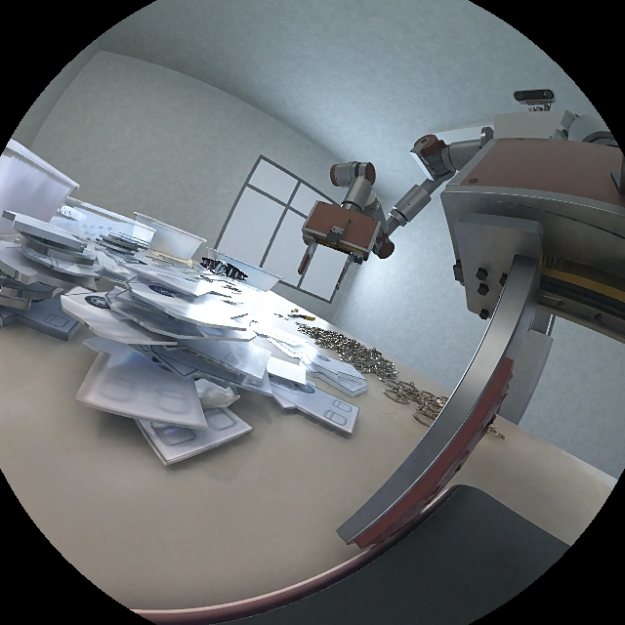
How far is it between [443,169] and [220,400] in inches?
35.64

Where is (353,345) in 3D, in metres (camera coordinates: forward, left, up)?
(0.319, -0.055, -0.044)

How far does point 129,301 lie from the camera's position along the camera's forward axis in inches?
2.17

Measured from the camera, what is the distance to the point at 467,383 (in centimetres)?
3.5

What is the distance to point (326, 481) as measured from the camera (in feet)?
0.205

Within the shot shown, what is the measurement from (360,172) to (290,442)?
58.4 centimetres

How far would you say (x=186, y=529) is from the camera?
29 millimetres

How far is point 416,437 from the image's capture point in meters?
0.118

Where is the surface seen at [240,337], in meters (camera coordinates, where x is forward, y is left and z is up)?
(0.074, 0.023, -0.008)

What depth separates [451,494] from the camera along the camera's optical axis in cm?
4.2

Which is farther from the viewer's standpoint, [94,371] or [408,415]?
[408,415]

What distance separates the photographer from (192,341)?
78 millimetres

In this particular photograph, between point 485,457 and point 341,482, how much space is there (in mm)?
122

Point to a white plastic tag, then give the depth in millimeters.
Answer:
(329, 367), 174 millimeters

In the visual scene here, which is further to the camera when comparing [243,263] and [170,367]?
[243,263]

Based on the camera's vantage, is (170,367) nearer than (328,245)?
Yes

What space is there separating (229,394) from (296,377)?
4.8 centimetres

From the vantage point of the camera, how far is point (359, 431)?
106 mm
